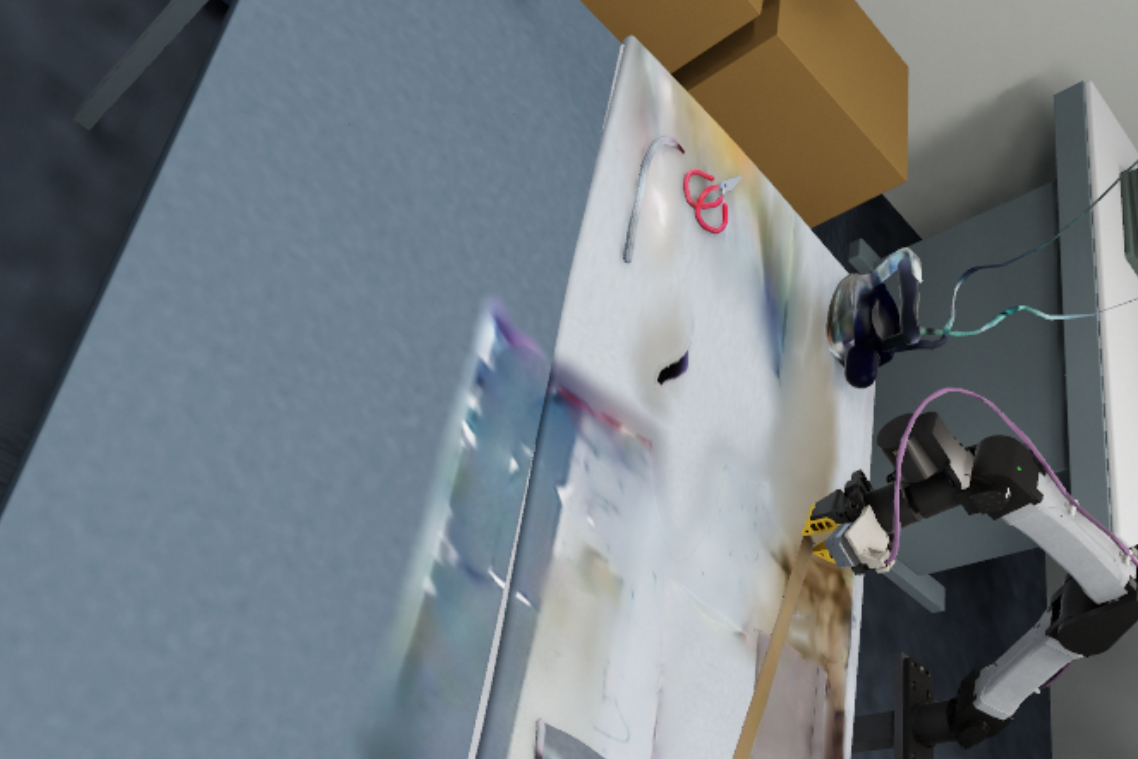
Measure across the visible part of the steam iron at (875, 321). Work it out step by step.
True span ≈ 15.6 cm
Edge pixels: (827, 346), (919, 300)
Span in the image = √((919 - 827)² + (346 - 300)²) = 103 px
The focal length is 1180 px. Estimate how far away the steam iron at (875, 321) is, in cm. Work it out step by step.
Distance = focal length · true span / span in the image = 1180 · 15.6 / 103 = 178.7 cm
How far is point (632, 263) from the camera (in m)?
1.54
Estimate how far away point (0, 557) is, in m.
0.88
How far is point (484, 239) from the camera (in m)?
1.35
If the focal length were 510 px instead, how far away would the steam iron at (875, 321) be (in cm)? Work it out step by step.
Distance = focal length · true span / span in the image = 510 · 15.6 / 103 = 77.2 cm
